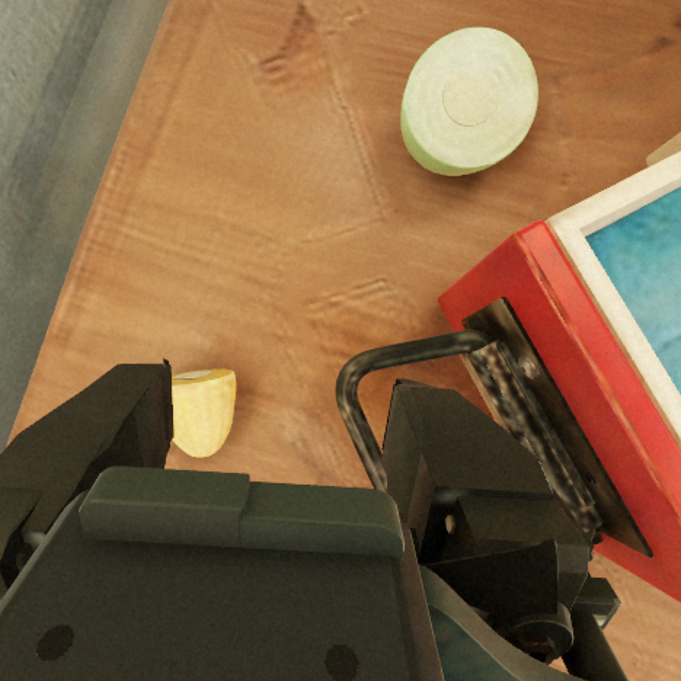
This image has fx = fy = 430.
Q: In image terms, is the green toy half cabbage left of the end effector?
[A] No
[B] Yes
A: A
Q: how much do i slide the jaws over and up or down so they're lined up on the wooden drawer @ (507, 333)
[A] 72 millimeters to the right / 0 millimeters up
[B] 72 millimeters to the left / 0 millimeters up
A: A
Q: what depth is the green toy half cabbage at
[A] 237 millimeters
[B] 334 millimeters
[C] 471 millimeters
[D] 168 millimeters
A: D
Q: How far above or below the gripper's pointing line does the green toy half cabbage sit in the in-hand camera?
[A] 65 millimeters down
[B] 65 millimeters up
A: B
